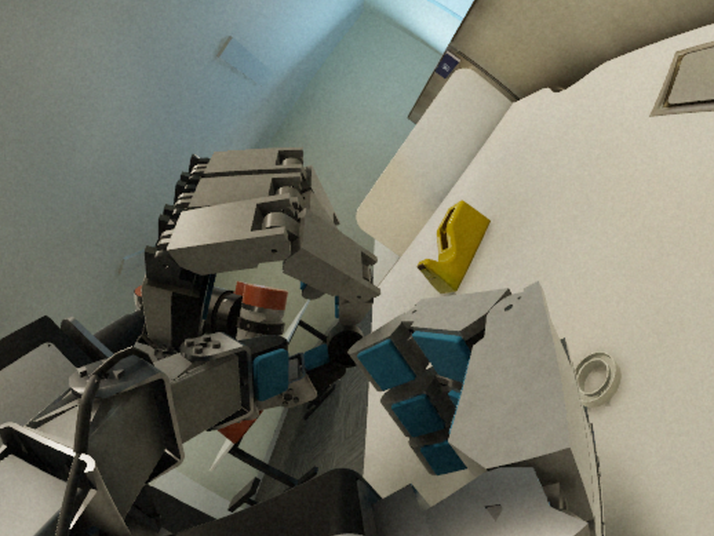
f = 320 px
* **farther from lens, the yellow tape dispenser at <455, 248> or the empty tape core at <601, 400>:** The yellow tape dispenser.
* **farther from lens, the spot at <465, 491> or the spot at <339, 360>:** The spot at <339, 360>.
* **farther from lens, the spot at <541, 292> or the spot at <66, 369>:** The spot at <66, 369>.
